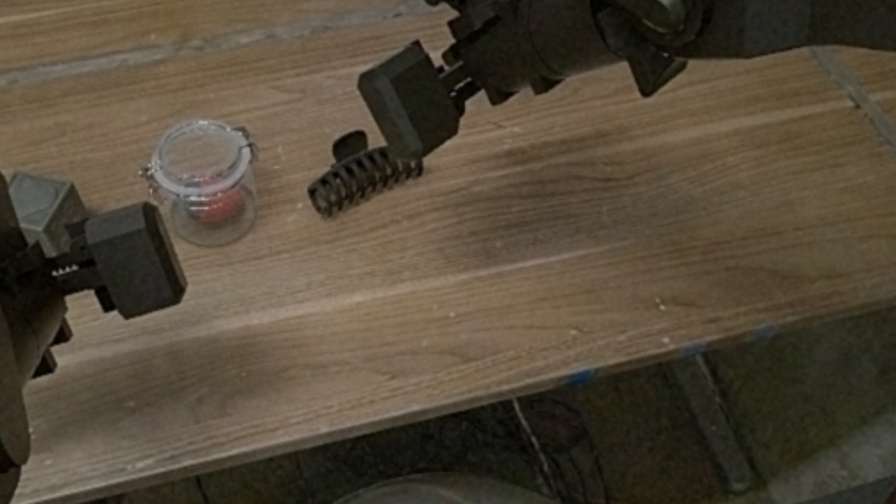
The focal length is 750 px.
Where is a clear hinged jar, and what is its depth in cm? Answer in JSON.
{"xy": [204, 193], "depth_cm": 60.6}
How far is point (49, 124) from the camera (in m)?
0.749
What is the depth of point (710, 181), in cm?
71.9
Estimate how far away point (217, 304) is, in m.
0.640
